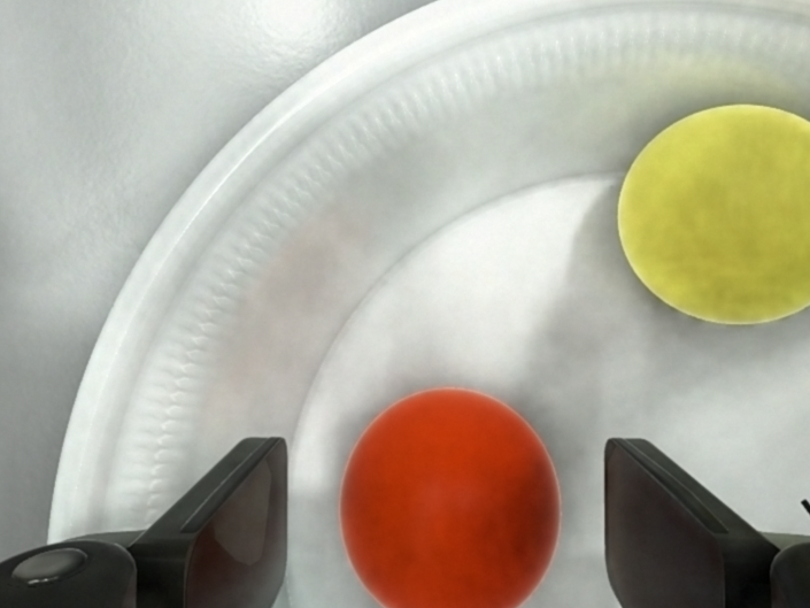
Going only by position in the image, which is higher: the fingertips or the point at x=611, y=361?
the point at x=611, y=361
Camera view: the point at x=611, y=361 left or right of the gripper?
right
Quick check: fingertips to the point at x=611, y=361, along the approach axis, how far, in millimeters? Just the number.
34
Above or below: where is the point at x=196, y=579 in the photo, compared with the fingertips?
below
